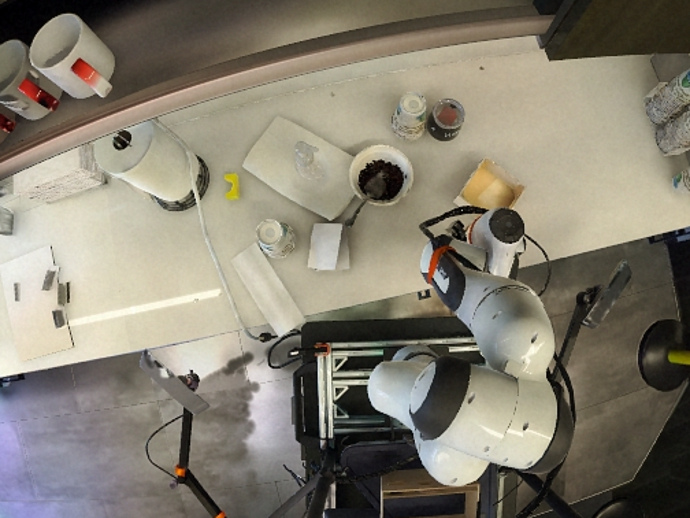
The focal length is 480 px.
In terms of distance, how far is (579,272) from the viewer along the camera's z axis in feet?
6.593

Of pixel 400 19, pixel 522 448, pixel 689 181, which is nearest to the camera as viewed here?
pixel 522 448

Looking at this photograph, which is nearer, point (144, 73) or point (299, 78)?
point (144, 73)

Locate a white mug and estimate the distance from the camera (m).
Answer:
[13,73], 0.514 m

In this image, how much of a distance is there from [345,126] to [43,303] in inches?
39.56

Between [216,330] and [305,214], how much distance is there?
375 millimetres

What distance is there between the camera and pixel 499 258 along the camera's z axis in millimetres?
837

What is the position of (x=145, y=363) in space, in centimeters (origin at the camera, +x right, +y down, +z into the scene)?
(-38.1, 19.9, 83.9)

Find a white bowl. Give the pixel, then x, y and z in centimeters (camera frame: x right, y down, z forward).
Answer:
(371, 155), at (6.8, -26.0, 117.4)

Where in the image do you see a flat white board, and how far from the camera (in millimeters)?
[21, 277], 1205 millimeters

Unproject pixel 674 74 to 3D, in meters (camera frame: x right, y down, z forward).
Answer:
(1.003, -0.570, 1.134)

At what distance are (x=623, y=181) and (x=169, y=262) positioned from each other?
1.280 m

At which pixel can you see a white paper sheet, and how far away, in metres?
(279, 302), 1.171 metres

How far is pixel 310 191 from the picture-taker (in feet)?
3.933

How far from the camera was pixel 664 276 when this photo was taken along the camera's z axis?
78.41 inches

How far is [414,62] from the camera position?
1218 millimetres

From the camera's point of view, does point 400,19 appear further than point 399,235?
No

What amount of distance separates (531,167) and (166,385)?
1036 mm

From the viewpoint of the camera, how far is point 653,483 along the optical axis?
1.871m

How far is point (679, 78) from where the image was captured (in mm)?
1007

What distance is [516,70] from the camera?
4.040ft
